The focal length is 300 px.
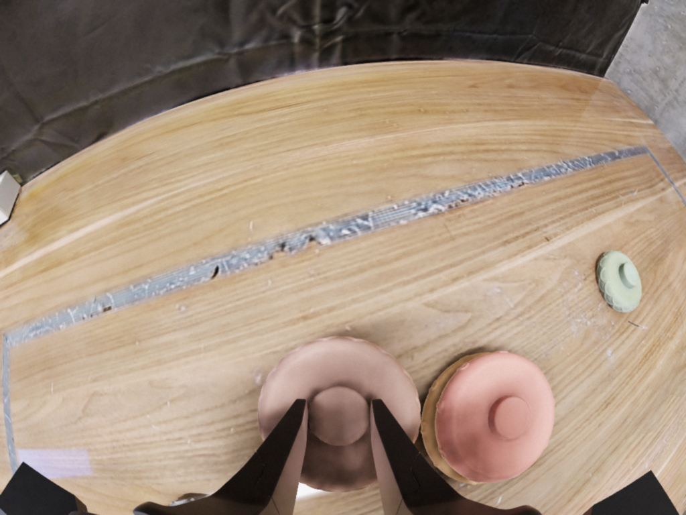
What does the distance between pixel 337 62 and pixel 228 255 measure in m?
0.318

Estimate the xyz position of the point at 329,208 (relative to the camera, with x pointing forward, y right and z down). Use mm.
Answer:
(256, -11, -42)

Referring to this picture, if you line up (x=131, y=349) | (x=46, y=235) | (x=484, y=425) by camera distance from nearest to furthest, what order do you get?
1. (x=484, y=425)
2. (x=131, y=349)
3. (x=46, y=235)

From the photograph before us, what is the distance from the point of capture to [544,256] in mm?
237

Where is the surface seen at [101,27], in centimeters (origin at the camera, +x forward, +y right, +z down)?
(19.1, -27.0, -25.6)

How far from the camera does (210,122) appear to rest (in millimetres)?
316

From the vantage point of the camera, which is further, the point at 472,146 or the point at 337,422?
the point at 472,146

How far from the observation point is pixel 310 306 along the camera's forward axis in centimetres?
21.6

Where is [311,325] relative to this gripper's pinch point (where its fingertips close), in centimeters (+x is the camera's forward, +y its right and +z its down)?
(9.3, -1.8, -1.5)

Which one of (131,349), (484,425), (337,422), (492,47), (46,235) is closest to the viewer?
(337,422)

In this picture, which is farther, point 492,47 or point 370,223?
point 492,47

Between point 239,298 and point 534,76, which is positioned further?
point 534,76

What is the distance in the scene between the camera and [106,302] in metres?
0.211

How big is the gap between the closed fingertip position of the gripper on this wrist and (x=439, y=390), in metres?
0.089

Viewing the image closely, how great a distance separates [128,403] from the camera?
0.174 m

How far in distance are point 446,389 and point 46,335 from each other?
356mm

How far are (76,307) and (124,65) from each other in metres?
0.286

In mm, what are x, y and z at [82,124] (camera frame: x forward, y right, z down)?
(281, -361, -184)

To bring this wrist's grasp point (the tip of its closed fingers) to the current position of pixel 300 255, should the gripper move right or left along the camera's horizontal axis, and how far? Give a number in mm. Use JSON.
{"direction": "left", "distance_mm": 30}

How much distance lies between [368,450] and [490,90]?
0.459 metres

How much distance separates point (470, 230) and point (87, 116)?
489mm

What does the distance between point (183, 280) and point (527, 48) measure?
66.2cm

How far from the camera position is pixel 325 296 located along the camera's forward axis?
0.220 m

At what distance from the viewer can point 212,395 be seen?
18.4 cm

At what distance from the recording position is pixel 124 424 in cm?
16.6

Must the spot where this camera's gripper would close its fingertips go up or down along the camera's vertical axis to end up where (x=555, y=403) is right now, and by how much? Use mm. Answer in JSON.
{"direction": "down", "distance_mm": 52}

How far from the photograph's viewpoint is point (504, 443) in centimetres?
13.8
